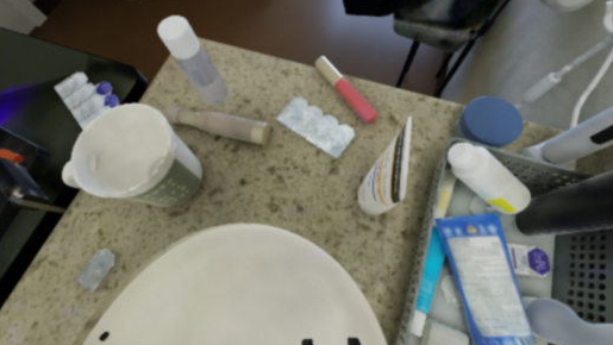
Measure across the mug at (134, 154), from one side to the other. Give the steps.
Actual size ≈ 9.2 cm
Opposite edges: (128, 199), (142, 104)
Size in the image = √((142 − 128)² + (199 − 104)²) = 96 px
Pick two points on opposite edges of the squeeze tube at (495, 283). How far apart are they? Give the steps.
Actual size ≈ 5.1 cm
Opposite edges: (460, 294), (516, 278)
Size in the image = √((516 − 460)² + (294 − 278)²) = 58 px
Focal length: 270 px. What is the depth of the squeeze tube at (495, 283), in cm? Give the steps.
Distance = focal length × actual size ÷ size in the image = 270 × 5.1 ÷ 58 = 23.7 cm
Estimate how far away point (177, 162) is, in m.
0.27
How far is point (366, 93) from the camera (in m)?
0.37
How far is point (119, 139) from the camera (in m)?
0.29
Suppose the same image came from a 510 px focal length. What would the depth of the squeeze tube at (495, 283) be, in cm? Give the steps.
Distance = focal length × actual size ÷ size in the image = 510 × 5.1 ÷ 58 = 44.8 cm
